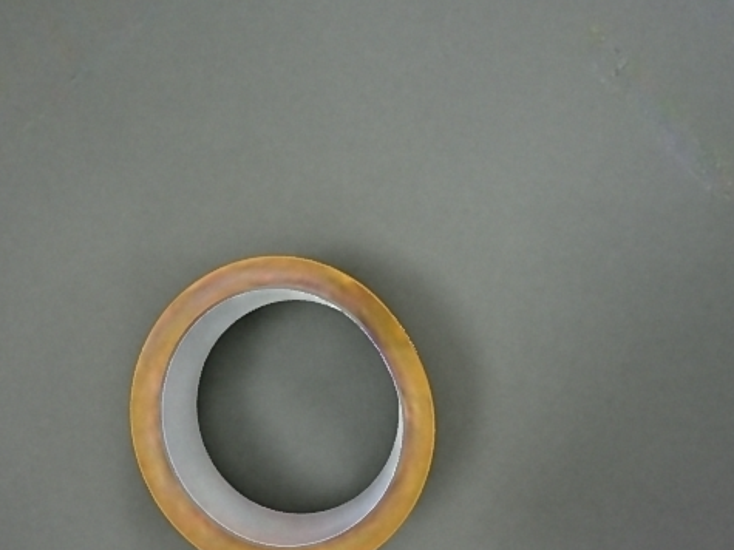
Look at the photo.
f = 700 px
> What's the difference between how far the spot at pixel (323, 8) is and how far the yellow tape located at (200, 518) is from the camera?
Approximately 2.3 inches.
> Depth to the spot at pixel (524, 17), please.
About 10.5 inches from the camera.
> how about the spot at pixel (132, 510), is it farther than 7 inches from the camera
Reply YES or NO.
YES
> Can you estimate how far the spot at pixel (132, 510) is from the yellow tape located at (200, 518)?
The distance is about 2.1 inches.
